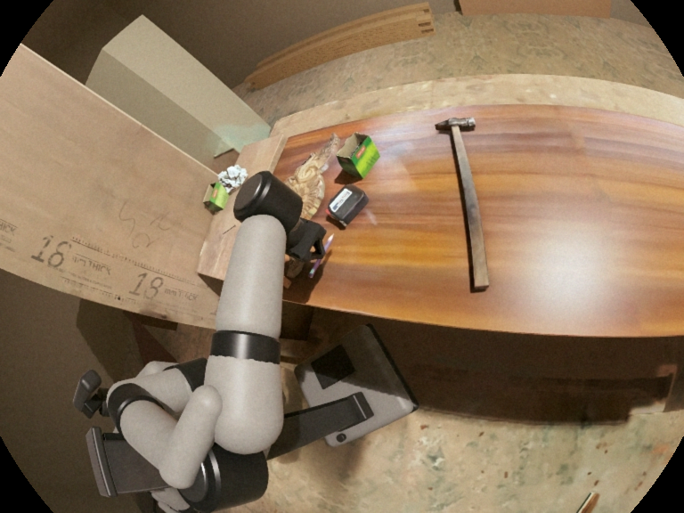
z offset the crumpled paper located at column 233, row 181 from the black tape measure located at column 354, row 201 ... 327 mm.
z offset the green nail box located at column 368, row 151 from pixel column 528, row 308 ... 226 mm.
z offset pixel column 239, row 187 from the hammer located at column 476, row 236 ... 485 mm.
